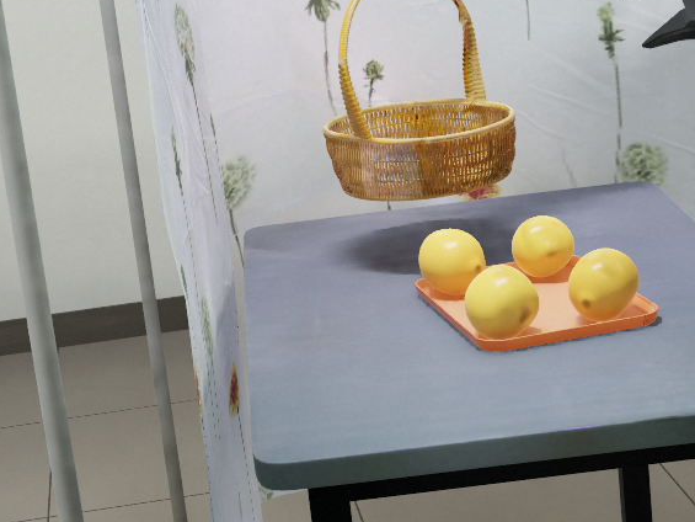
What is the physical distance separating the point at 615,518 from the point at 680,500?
0.460 feet

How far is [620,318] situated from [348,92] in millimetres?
463

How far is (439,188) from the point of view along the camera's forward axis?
7.583ft

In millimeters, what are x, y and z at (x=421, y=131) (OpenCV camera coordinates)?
(100, -176, 2529)

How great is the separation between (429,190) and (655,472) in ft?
4.813

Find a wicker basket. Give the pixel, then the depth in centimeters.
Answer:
(429, 166), 229.8 centimeters

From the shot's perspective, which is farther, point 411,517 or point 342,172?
point 411,517

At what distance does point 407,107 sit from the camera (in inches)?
99.47

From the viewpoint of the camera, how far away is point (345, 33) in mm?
2301

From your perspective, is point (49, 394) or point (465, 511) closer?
point (49, 394)

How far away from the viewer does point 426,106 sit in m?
2.523

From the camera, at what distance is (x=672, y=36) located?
1893mm

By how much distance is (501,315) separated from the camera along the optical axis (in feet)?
6.630

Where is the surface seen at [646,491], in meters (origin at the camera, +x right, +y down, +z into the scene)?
(0.444, 0.343, 2.765)

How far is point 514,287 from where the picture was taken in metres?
2.023

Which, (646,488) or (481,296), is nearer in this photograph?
(481,296)

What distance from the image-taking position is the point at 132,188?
279.9 centimetres

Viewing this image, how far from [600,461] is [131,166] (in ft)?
3.777

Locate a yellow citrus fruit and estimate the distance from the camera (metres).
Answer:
(438, 261), 2.221 metres
